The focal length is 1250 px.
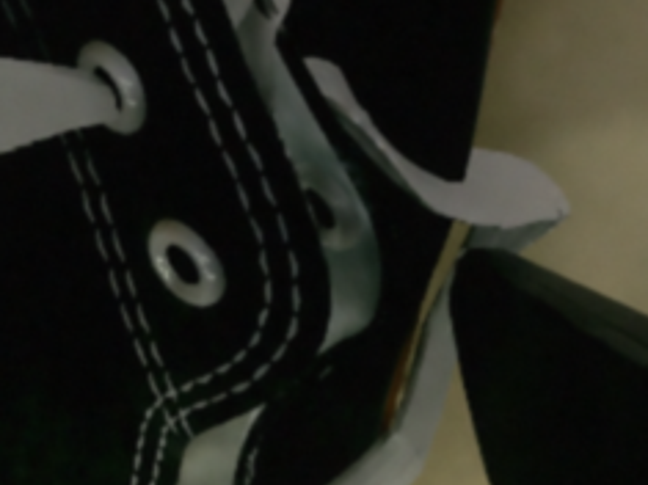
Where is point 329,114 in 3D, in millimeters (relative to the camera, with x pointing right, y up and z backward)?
(0, 11, -106)

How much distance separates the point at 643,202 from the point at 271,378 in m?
0.083

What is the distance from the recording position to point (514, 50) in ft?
0.542

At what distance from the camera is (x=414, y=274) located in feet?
0.461

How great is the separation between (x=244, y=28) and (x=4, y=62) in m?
0.021

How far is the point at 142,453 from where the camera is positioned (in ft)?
0.461

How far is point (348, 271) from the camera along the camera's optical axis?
0.391 feet

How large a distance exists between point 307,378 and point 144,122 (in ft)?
0.129

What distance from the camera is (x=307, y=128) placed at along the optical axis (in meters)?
0.110

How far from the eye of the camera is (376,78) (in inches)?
4.94

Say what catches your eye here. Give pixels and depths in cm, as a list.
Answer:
- lace (514, 210): 13.9 cm

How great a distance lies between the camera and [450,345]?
0.538 ft

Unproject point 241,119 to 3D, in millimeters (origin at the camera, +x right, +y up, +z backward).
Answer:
(-7, 10, -102)

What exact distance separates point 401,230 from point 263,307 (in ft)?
0.093

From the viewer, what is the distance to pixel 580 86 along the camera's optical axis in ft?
0.556
